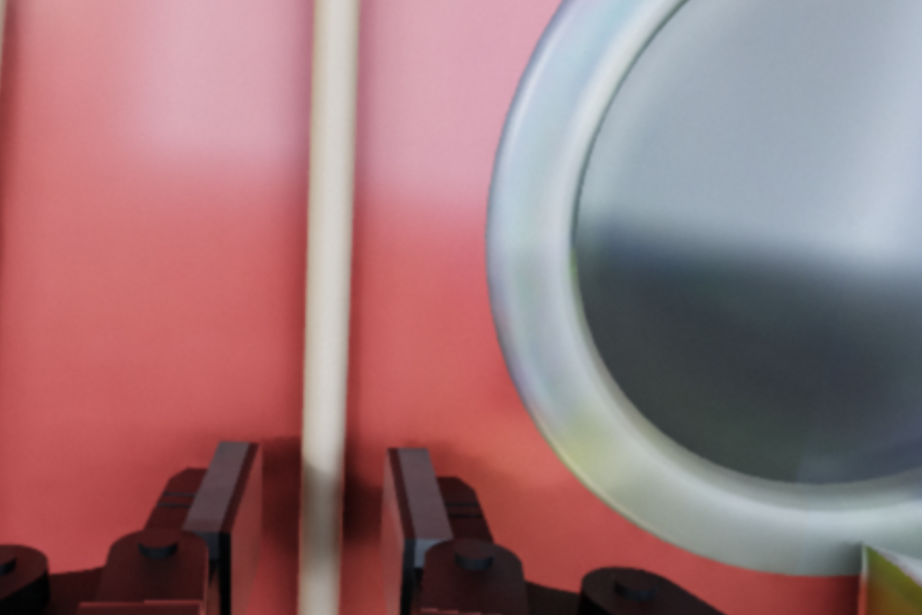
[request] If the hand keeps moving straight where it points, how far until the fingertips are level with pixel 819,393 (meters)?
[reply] 0.018 m
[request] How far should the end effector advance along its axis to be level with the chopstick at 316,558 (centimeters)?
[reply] 0.5 cm
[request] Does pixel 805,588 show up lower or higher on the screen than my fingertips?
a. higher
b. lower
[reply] b
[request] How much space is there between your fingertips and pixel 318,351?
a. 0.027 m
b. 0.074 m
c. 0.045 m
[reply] a
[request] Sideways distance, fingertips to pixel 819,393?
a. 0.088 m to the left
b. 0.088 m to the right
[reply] b
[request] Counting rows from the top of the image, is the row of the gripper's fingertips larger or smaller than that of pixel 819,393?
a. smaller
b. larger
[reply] b
